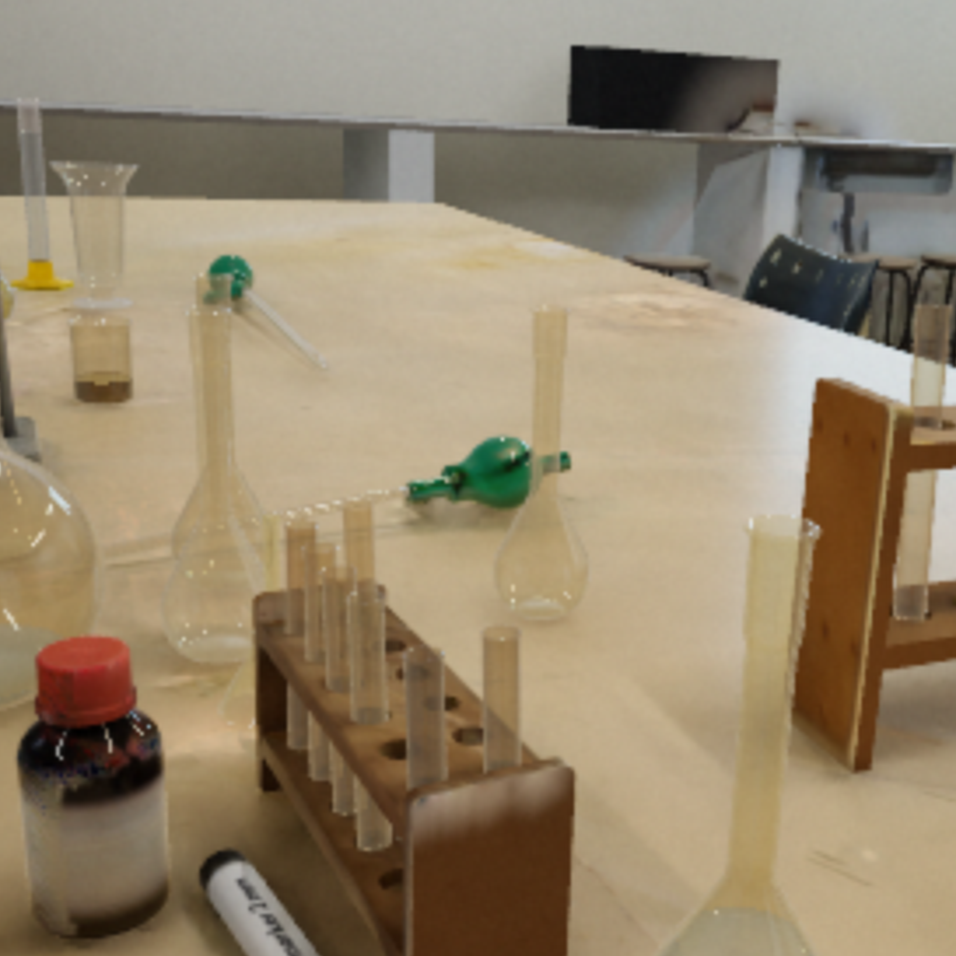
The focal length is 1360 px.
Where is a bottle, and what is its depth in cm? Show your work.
Position in the image: (85, 796)
Edges: (88, 725), (100, 938)
Apparent size = sqrt((100 - 88)**2 + (938 - 725)**2) = 213 px
Real size ~ 7.5 cm
Depth = focal length * real size / apparent size = 1360 * 7.5 / 213 = 47.9 cm
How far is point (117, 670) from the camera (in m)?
0.449
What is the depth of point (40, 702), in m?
0.448
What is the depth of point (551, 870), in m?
0.432
